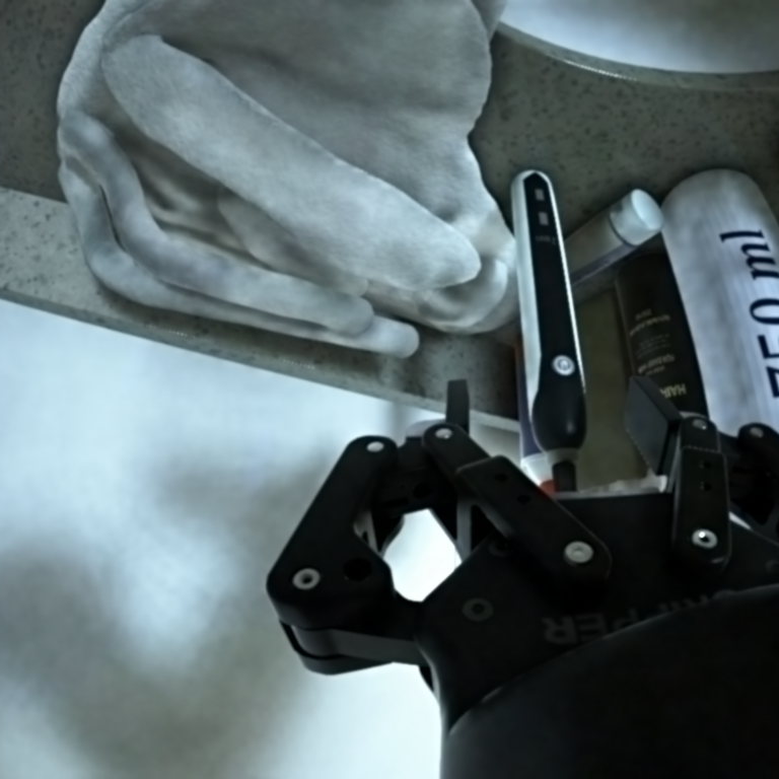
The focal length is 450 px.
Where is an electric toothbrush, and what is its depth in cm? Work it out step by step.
Location: (556, 342)
Edges: (522, 334), (576, 328)
Span in the image = √((576 − 522)² + (334 − 328)²) = 54 px
Actual span ≈ 2.5 cm
Distance from the camera = focal length × actual span / span in the image = 450 × 2.5 / 54 = 20.8 cm
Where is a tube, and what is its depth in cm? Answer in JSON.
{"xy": [605, 240], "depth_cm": 25.0}
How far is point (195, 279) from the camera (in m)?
0.202
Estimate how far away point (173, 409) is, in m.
0.260
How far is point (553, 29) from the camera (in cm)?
18.9
